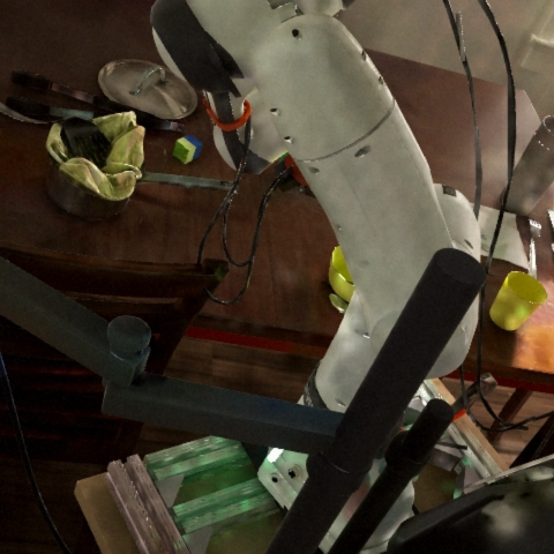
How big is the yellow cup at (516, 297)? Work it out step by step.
Actual size ≈ 10.3 cm
Edge pixels: (494, 320), (535, 279)
Size in the image = √((535 - 494)² + (320 - 279)²) = 58 px
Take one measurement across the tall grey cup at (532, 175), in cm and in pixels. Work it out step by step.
Actual size ≈ 8.0 cm
Edge pixels: (516, 165), (549, 187)
Size in the image = √((549 - 516)² + (187 - 165)²) = 40 px
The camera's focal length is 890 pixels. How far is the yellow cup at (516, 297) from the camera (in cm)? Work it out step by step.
Distance from the camera = focal length · actual size / size in the image = 890 · 10.3 / 58 = 158.1 cm
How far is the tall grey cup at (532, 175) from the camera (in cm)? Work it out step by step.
Distance from the camera = focal length · actual size / size in the image = 890 · 8.0 / 40 = 178.0 cm
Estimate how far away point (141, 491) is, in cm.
105.3
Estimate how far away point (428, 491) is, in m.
1.223
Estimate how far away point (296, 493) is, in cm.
108.4
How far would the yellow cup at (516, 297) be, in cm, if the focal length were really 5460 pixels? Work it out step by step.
Distance from the camera = focal length · actual size / size in the image = 5460 · 10.3 / 58 = 969.6 cm
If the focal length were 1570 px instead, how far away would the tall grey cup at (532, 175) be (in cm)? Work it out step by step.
Distance from the camera = focal length · actual size / size in the image = 1570 · 8.0 / 40 = 314.0 cm
